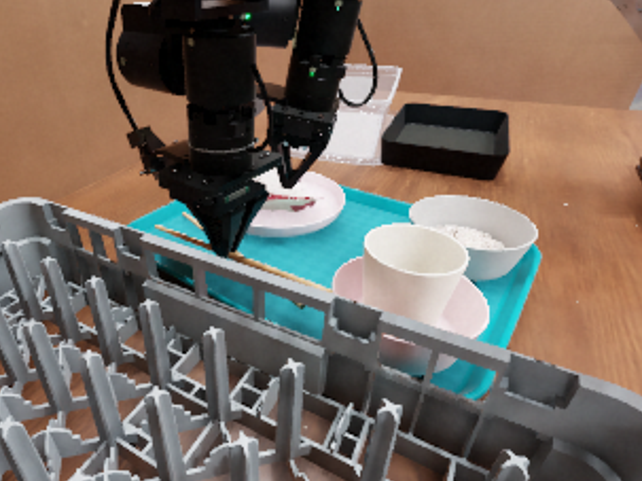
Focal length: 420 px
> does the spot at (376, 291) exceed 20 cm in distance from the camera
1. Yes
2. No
1.
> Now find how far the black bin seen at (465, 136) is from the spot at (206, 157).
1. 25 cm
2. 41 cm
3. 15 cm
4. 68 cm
4.
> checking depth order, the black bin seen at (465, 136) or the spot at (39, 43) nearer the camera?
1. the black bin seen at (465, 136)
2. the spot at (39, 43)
2.
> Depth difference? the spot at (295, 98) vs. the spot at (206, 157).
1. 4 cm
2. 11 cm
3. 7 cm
2.
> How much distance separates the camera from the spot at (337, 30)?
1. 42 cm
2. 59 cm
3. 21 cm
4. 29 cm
1.
